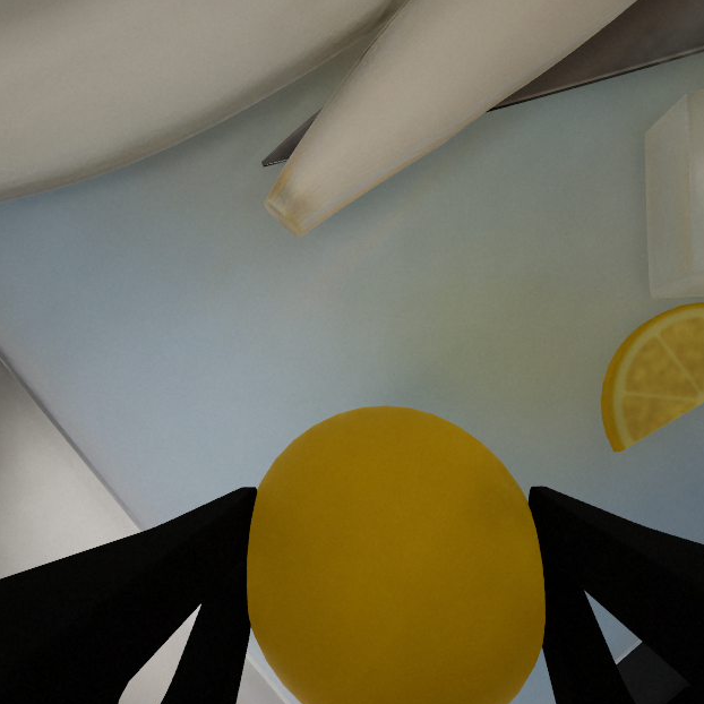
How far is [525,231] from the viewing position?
0.188 m

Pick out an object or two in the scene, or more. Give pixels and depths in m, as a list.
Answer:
- long white radish (463, 71): 0.146 m
- yellow lemon (413, 563): 0.094 m

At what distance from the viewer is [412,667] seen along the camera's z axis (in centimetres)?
9.1

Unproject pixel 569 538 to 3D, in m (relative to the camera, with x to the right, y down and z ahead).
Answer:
(0.031, 0.027, 0.094)

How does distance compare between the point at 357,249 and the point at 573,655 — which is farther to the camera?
the point at 357,249

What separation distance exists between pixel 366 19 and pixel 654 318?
0.352 ft

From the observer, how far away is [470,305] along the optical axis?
187 millimetres

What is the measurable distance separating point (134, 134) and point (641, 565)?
146 mm

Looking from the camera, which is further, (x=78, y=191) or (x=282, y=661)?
(x=78, y=191)

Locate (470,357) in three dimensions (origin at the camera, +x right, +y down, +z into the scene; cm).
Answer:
(3.3, 0.2, 18.6)

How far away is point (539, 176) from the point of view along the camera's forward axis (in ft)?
0.622

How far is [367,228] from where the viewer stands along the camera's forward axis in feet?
0.623

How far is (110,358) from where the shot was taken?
0.620 ft

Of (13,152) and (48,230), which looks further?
(48,230)

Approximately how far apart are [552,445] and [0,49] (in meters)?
0.163

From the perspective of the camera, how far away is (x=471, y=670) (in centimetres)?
9.3

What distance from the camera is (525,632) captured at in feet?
0.325

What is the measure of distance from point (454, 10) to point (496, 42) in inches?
0.44
